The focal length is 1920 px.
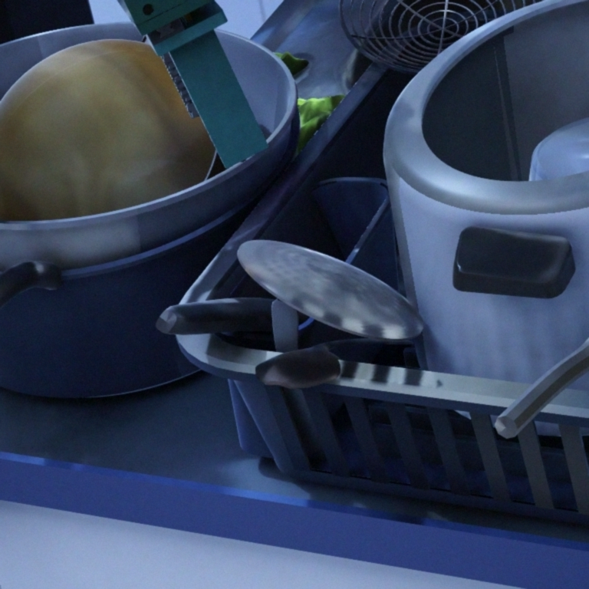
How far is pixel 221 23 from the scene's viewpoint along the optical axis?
0.916 meters

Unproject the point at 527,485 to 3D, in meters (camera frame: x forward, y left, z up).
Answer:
(1.010, -0.123, -0.101)

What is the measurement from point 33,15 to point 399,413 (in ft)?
2.375

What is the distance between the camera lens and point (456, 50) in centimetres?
101.9

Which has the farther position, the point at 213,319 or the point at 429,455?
the point at 429,455

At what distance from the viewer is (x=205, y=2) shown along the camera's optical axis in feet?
2.970

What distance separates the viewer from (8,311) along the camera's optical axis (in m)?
1.106

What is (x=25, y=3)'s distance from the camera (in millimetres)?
1570

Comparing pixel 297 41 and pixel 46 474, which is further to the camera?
pixel 297 41

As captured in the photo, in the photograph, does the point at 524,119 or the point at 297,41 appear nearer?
the point at 524,119

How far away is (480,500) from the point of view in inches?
39.54

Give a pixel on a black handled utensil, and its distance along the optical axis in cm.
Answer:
[189,321], 93.7 cm

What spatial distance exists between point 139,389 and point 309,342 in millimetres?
167

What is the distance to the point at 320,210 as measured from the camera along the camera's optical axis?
1.135 m

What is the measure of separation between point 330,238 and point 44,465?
0.703 feet

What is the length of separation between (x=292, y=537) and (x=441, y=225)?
8.70 inches

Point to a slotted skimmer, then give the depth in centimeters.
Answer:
(365, 306), 96.4 centimeters

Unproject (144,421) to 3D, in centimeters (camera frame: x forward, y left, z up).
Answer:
(113.2, 8.9, -7.5)

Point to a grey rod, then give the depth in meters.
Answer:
[564,376], 0.700 meters

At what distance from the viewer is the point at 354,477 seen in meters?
1.049
